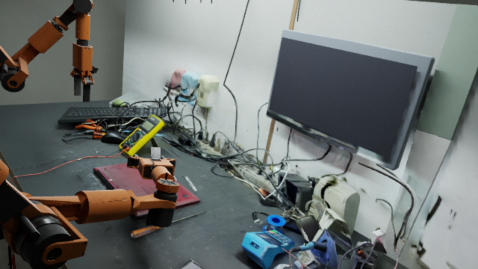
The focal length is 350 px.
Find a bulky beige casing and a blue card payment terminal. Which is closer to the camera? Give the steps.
Bulky beige casing: pixel (333, 194), depth ≈ 102.1 cm
Blue card payment terminal: pixel (258, 248), depth ≈ 87.4 cm
Depths: 87.4 < 102.1
Closer: blue card payment terminal
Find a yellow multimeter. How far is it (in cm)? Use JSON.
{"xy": [147, 131], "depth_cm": 141.0}
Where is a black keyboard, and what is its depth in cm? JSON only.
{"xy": [79, 116], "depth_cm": 158.5}
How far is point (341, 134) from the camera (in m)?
1.033
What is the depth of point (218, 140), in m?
1.492
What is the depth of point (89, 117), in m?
1.578
